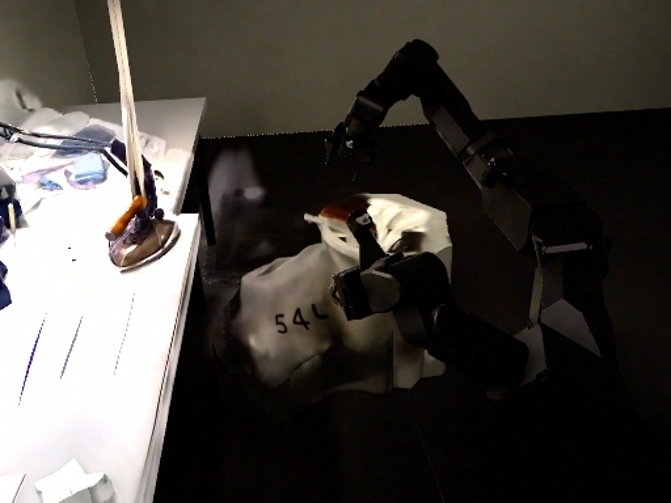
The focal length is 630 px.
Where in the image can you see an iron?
[135,233]

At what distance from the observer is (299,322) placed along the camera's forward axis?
6.911ft

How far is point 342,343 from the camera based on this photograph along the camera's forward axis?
2.214 metres

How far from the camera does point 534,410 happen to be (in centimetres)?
82.1

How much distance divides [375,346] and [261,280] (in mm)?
452

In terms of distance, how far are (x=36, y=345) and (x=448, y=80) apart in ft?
3.715

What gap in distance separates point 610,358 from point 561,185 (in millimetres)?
451

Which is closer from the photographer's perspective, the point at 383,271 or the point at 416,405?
the point at 383,271

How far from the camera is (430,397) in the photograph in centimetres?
183.0

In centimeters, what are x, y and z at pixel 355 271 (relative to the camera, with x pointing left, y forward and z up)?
(-2.7, 84.0, -2.7)

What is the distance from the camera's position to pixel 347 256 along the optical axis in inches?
81.24

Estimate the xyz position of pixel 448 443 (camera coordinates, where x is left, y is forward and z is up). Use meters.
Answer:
(-0.301, 1.673, -0.509)

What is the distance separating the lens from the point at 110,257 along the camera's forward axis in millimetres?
1533

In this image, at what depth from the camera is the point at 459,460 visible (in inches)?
63.82

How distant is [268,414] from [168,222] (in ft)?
2.507

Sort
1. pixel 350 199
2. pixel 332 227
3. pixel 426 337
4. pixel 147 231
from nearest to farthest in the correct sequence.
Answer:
pixel 426 337 < pixel 147 231 < pixel 332 227 < pixel 350 199

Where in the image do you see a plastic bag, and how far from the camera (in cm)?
[283,317], 212.1 cm

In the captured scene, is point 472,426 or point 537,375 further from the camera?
point 472,426

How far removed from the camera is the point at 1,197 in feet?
5.517
